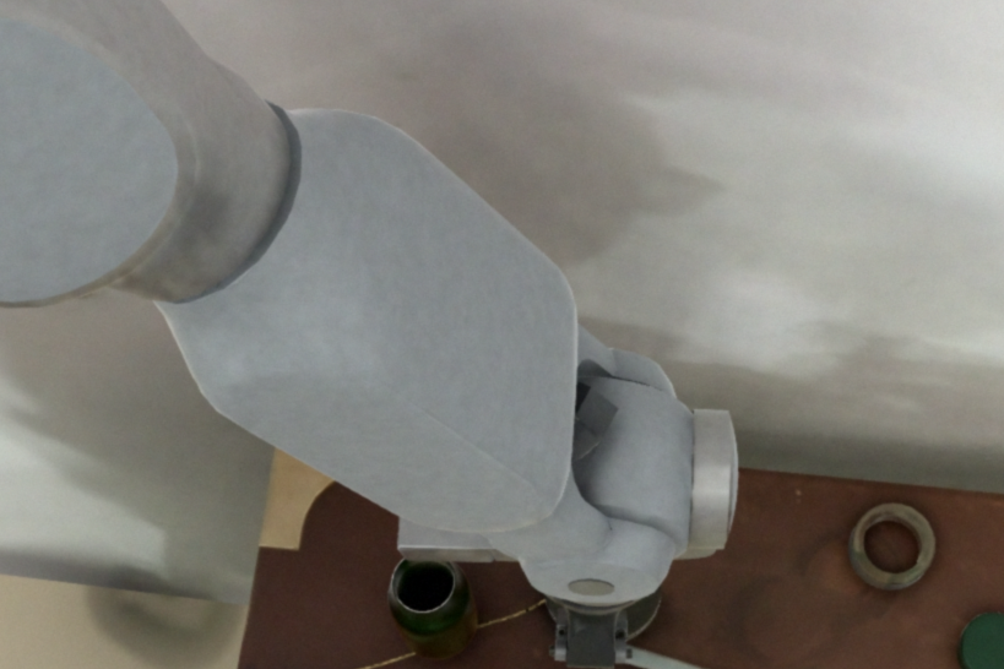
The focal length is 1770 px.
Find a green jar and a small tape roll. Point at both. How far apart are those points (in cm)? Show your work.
Green jar: at (433, 602), depth: about 104.6 cm
Small tape roll: at (904, 511), depth: about 104.6 cm
Offset in the image plane: about 28.3 cm
Depth offset = 104.6 - 104.6 = 0.0 cm
Total distance = sqrt(offset in the image plane^2 + depth offset^2) = sqrt(28.3^2 + 0.0^2) = 28.3 cm
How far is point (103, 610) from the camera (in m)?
1.80
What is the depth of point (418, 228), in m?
0.57
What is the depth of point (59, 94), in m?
0.41
